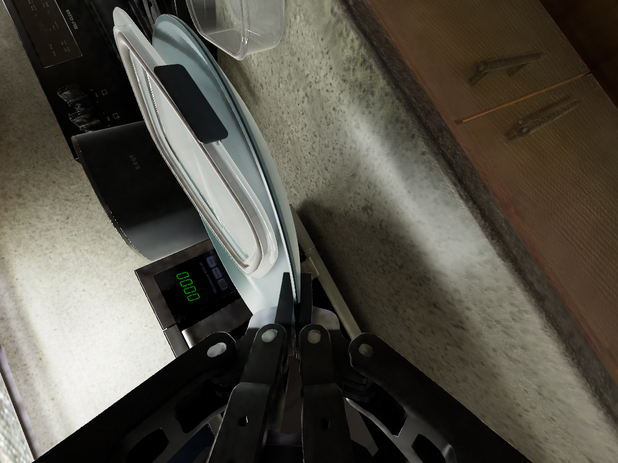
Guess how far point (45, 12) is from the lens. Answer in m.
About 0.583 m.
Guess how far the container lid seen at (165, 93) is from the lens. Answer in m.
About 0.124 m.
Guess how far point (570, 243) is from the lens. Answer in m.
About 0.286 m.
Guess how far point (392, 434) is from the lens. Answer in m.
About 0.076 m.
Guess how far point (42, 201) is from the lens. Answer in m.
About 0.574 m.
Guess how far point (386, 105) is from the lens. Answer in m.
About 0.210 m.
